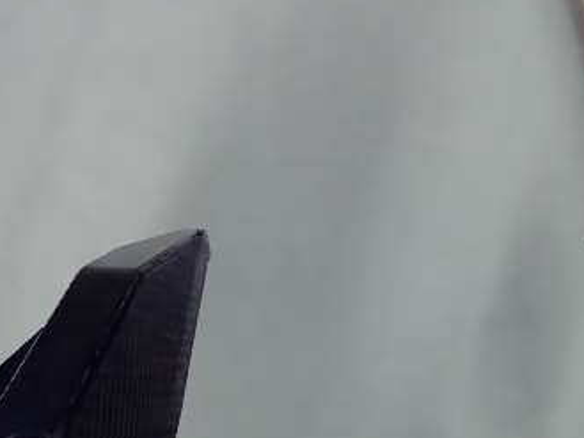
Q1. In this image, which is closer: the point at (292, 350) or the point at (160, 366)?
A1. point at (160, 366)

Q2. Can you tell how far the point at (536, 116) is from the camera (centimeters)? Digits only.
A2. 16.9

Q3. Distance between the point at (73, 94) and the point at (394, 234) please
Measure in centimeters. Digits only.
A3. 9.3

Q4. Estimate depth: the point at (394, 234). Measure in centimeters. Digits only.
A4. 17.1

